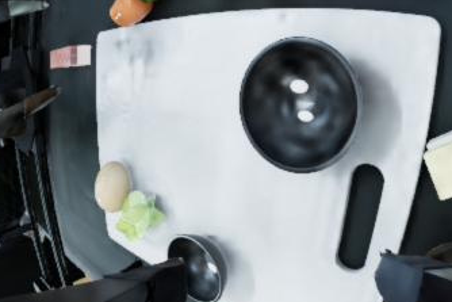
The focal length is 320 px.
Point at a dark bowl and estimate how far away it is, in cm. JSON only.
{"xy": [278, 117], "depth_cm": 21.5}
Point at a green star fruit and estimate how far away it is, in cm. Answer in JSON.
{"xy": [129, 222], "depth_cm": 30.5}
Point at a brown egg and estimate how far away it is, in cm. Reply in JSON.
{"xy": [111, 192], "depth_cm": 31.4}
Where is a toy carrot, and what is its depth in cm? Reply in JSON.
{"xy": [126, 10], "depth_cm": 24.9}
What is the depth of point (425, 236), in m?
0.195
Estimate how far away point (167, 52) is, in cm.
26.5
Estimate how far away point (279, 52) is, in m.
0.186
